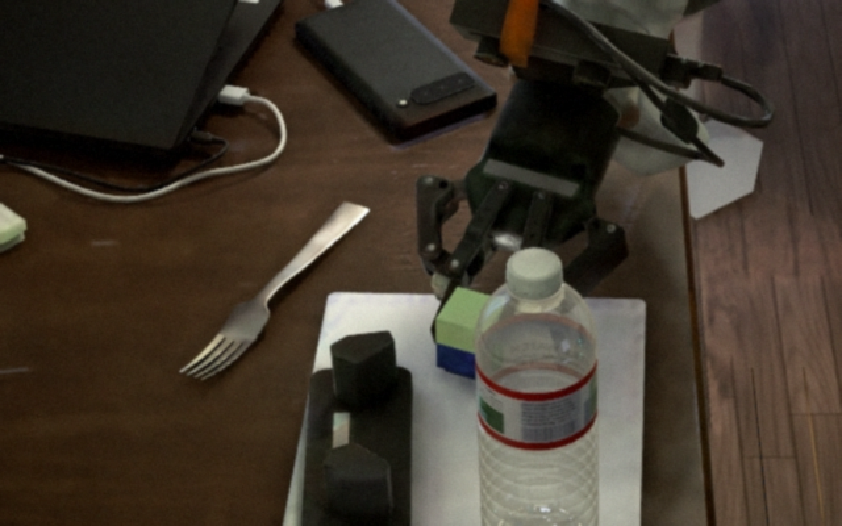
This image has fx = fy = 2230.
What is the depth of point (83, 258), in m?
1.460
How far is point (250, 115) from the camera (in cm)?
157.8
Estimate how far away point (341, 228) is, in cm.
146.5
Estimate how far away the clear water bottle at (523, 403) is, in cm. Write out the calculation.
Actual span ≈ 6.2 cm
Endpoints: (477, 404), (597, 402)
Span in pixels = √((597 − 477)² + (404 − 402)²) = 120 px
Depth = focal length × actual span / span in pixels = 2230 × 6.2 / 120 = 115.2 cm
